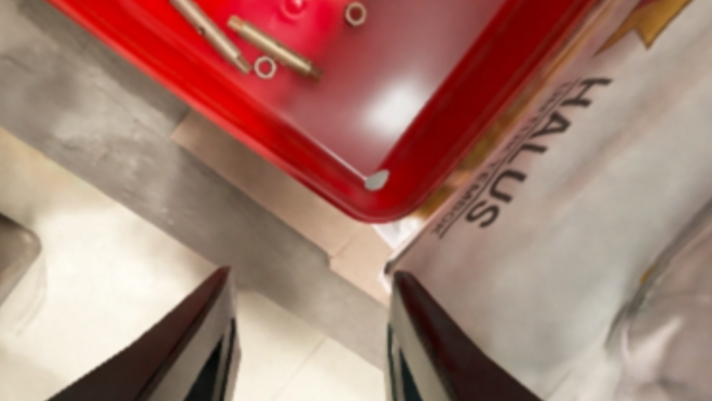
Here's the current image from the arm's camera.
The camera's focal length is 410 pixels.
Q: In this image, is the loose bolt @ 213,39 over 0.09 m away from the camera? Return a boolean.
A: true
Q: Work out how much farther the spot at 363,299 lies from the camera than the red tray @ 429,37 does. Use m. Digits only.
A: 0.158
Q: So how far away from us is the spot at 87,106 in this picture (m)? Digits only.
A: 0.307
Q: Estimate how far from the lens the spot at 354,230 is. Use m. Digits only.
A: 0.389
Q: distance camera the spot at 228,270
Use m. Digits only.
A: 0.093
